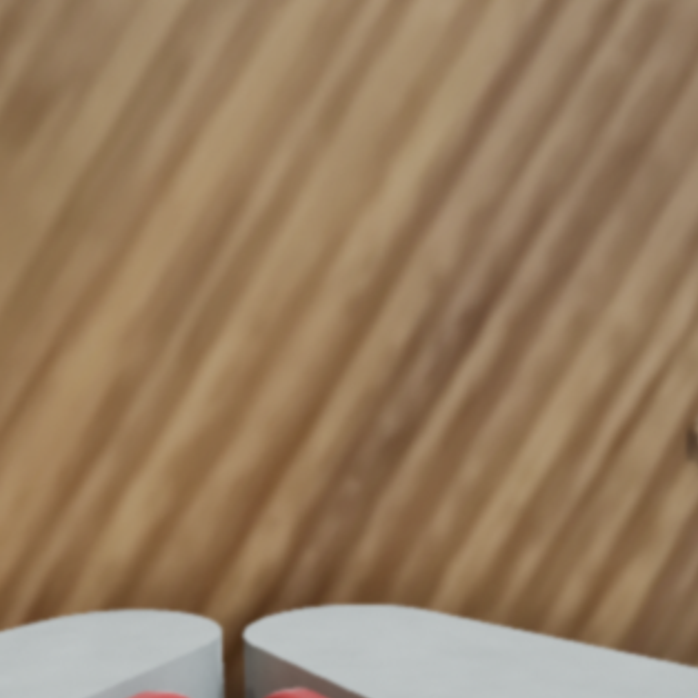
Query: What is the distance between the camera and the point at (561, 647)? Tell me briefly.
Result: Looks like 0.125 m.
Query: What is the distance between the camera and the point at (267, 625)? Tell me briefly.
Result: Looks like 0.135 m.
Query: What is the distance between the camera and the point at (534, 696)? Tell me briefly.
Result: Looks like 0.112 m.
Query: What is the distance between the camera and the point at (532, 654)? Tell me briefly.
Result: Looks like 0.124 m.
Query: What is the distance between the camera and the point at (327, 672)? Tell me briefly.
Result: Looks like 0.120 m.
